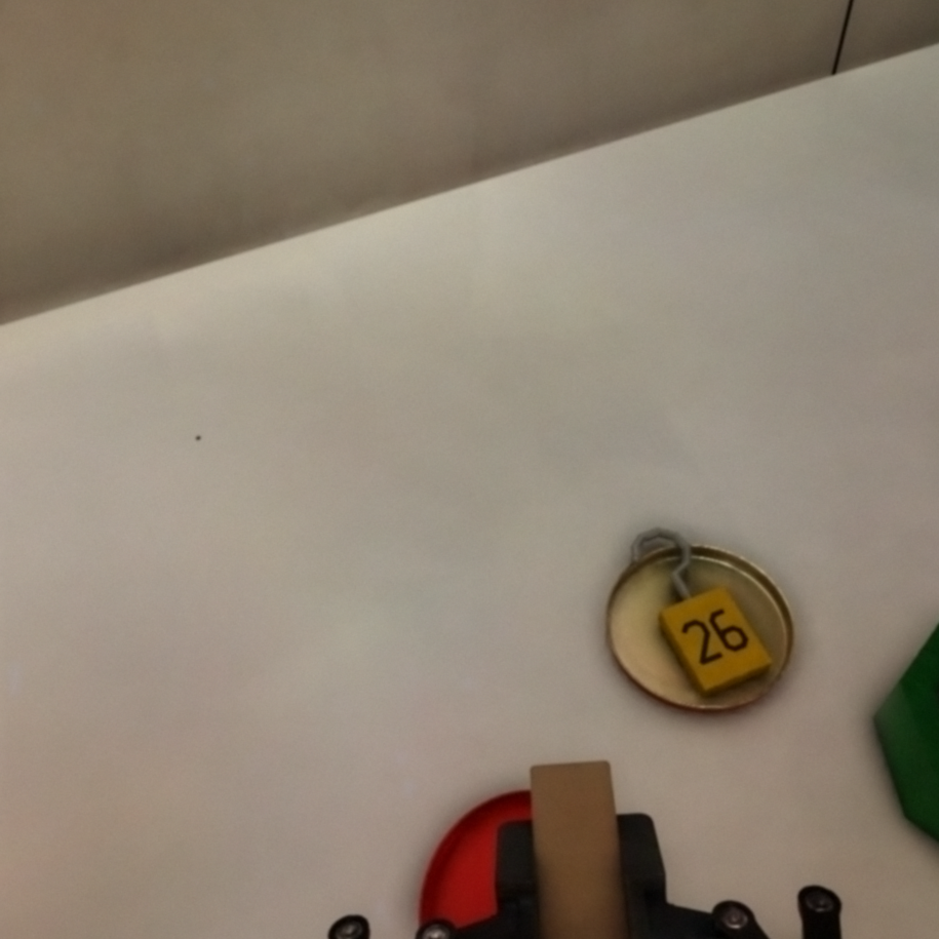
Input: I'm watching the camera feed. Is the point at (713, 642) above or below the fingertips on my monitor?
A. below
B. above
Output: B. above
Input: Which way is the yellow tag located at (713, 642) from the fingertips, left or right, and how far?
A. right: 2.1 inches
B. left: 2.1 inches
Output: A. right: 2.1 inches
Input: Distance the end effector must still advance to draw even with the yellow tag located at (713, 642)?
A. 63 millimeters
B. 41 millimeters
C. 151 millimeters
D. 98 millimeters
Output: D. 98 millimeters
